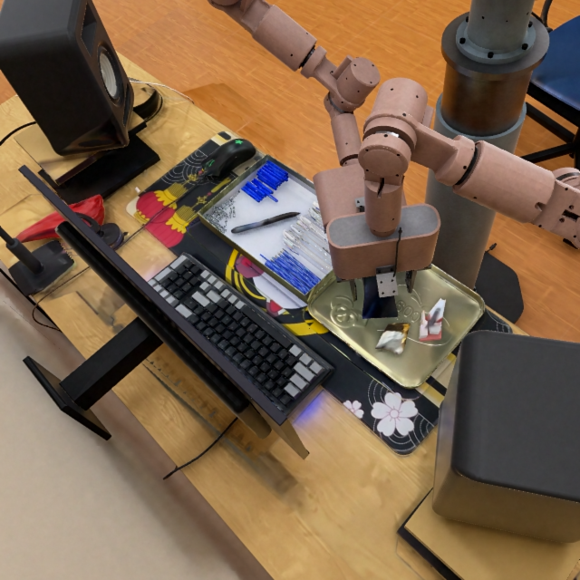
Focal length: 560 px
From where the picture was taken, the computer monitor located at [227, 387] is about 665 millimetres away.
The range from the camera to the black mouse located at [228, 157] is 1217 millimetres.
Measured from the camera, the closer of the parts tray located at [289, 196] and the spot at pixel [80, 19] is the spot at pixel [80, 19].
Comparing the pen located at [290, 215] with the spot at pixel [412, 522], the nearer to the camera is the spot at pixel [412, 522].
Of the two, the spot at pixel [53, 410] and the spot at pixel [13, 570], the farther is the spot at pixel [53, 410].
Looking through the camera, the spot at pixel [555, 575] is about 685 millimetres away.
